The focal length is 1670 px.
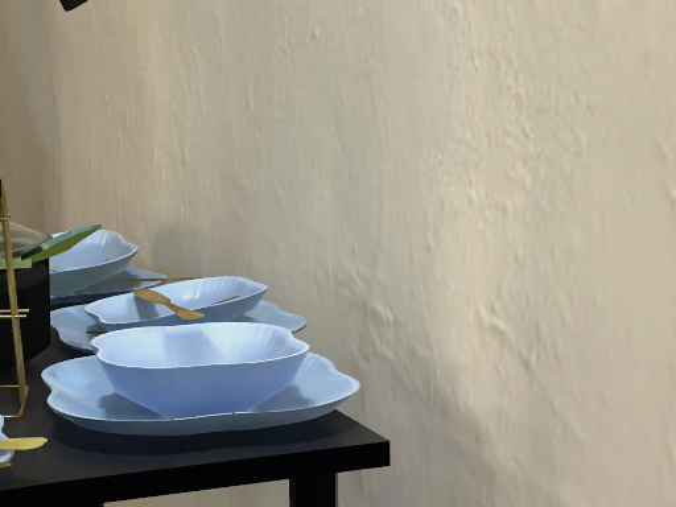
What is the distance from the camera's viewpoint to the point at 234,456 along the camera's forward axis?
1.254m

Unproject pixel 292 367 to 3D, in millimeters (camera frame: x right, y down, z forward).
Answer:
(-36, 91, 1335)

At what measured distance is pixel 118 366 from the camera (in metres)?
1.300

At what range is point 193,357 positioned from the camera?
1443mm

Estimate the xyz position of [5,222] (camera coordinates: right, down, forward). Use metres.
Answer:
(-0.280, -0.026, 1.411)

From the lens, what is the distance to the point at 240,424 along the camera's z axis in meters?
1.288

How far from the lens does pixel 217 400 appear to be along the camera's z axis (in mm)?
1321

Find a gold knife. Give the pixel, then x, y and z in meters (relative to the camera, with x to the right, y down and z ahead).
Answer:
(41, 441), at (-0.209, 0.133, 1.182)

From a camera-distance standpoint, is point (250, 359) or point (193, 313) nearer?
point (250, 359)

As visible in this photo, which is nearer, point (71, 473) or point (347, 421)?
point (71, 473)

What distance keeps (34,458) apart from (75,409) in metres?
0.097

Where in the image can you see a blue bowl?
(251, 358)

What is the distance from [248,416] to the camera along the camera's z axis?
1277 mm

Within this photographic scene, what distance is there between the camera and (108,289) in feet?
6.358

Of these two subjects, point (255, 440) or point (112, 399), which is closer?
point (255, 440)

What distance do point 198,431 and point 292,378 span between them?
0.338 ft

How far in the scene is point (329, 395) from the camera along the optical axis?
1384 millimetres

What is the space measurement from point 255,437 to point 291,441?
31mm

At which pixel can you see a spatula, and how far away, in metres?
[49, 247], 1.504 metres

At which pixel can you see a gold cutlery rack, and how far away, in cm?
(3, 205), 138.4 cm

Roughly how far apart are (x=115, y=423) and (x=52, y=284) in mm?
627
